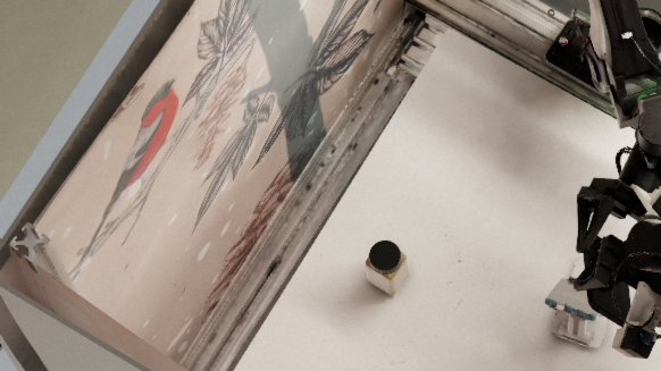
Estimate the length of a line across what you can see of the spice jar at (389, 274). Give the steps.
True span ~ 5.8 cm
Edge pixels: (368, 279), (409, 271)
Span in the image = sqrt((409 - 368)**2 + (279 - 271)**2) = 42 px
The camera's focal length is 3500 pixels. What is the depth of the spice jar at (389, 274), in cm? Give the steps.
Distance = focal length * true span / span in the image = 3500 * 5.8 / 42 = 483.3 cm
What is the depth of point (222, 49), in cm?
408.7
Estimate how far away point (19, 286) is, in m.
3.929
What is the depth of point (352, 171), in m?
4.869
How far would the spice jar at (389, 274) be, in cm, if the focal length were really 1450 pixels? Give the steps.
Distance = focal length * true span / span in the image = 1450 * 5.8 / 42 = 200.2 cm
